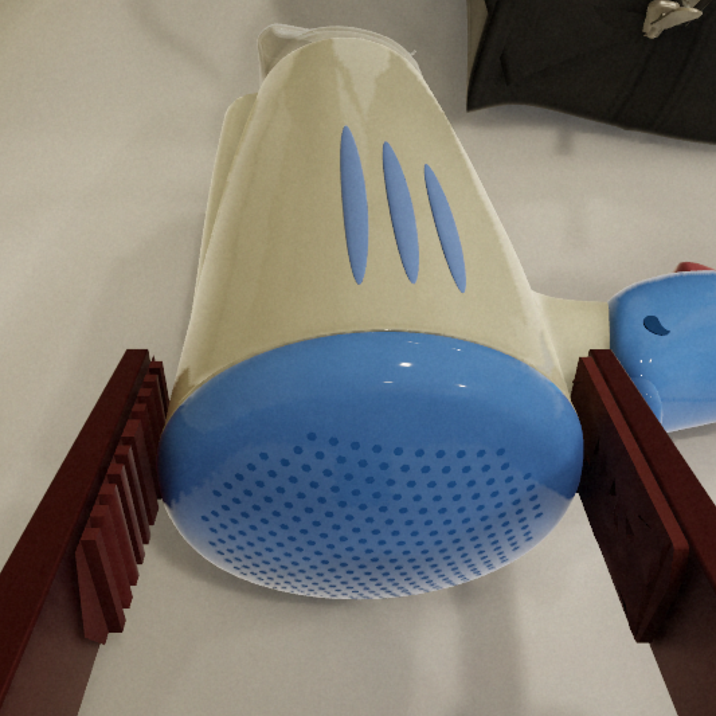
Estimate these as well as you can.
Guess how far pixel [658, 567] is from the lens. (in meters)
0.095 m
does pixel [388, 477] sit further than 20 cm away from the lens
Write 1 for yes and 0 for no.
0
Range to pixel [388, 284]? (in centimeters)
10.3 cm
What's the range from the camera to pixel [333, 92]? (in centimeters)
15.5 cm
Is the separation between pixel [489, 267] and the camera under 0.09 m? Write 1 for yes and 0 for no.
0
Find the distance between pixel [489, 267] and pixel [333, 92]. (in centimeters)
6.5 cm
